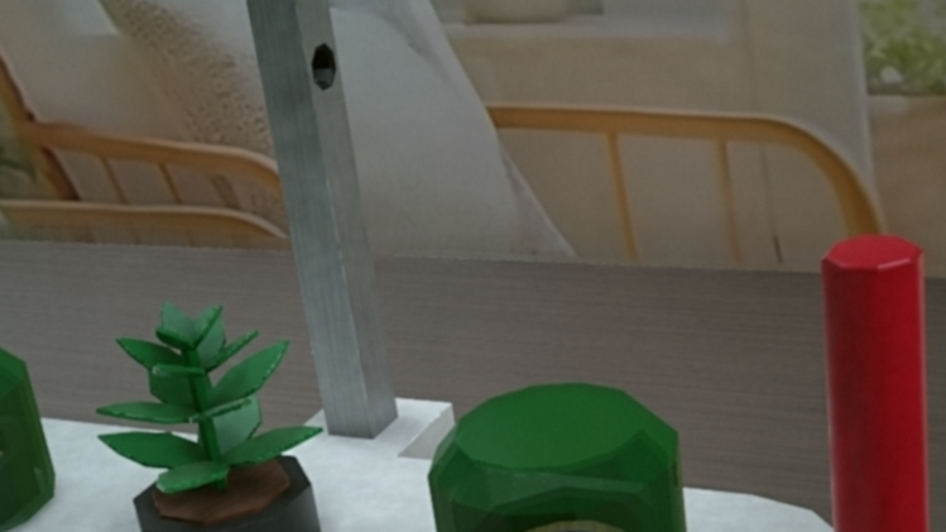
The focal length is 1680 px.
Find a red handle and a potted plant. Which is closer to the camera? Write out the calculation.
Red handle: at (883, 386), depth ~ 33.2 cm
Potted plant: at (226, 518), depth ~ 43.2 cm
Compare the depths: 33.2 < 43.2
Answer: red handle
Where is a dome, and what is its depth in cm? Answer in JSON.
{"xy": [606, 499], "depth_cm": 36.3}
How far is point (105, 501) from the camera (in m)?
0.491
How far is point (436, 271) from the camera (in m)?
0.809
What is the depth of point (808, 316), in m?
0.690
